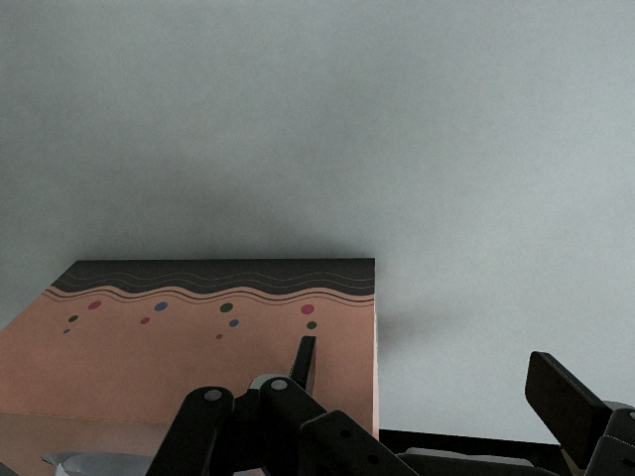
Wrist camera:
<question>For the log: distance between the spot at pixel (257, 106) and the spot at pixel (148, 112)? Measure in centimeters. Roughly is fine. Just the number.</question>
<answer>7</answer>
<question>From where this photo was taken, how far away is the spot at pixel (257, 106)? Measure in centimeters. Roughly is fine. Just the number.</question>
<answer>19</answer>
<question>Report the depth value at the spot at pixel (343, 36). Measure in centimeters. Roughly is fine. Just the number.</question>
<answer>17</answer>
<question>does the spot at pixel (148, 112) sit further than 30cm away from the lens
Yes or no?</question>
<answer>no</answer>
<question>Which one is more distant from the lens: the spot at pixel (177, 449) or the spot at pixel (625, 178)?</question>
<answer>spot at pixel (625, 178)</answer>
